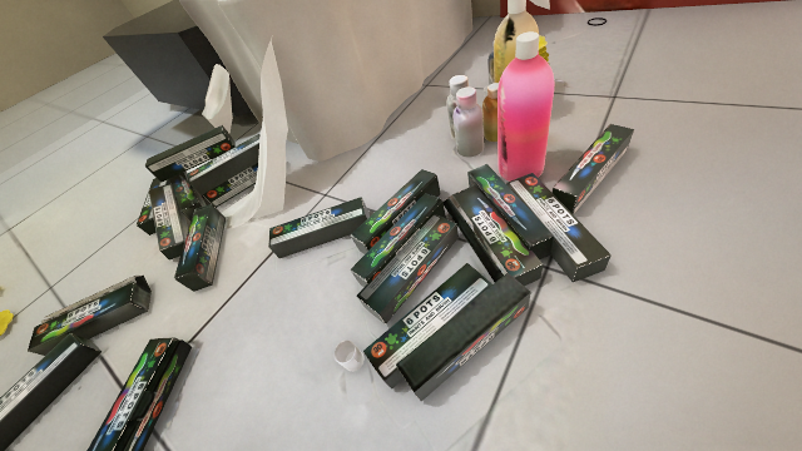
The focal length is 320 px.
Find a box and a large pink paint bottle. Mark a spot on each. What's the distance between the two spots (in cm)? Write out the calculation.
Box: pixel (341, 224), depth ≈ 49.3 cm
Large pink paint bottle: pixel (514, 155), depth ≈ 45.8 cm
Offset across the image ≈ 27.6 cm
Depth offset = 49.3 − 45.8 = 3.5 cm
Straight-line distance = √(offset across the image² + depth offset²) = √(27.6² + 3.5²) = 27.8 cm
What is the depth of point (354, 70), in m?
0.58
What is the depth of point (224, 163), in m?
0.61
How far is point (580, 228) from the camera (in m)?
0.38
